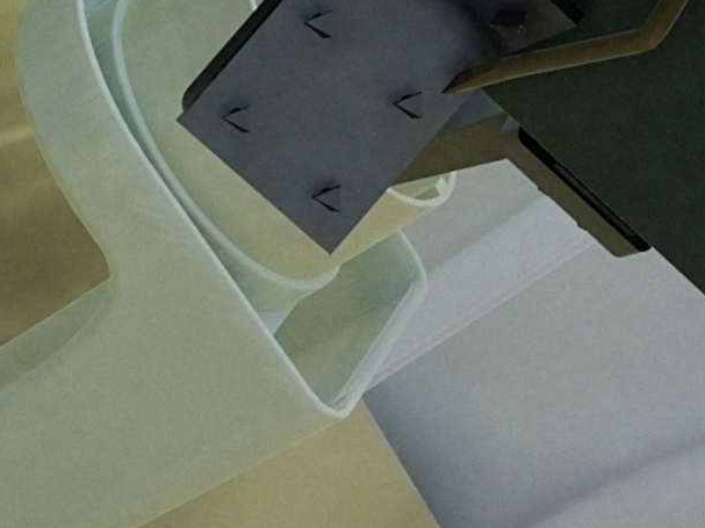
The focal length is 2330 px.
1. What is the Euclidean distance between the point at (178, 346) and the point at (612, 16)? (Unit: centimeters) Leave out the unit.
26.5
2. Which is farther away in this picture, the point at (560, 50) or the point at (214, 291)?
point at (214, 291)
3. Roughly how far is the point at (555, 195) from the point at (214, 291) in the actual scene? (Unit: centimeters) Leave out the unit.
20.3
4. Find the depth of the point at (141, 214). (Unit: centimeters) Leave out the unit.
53.0
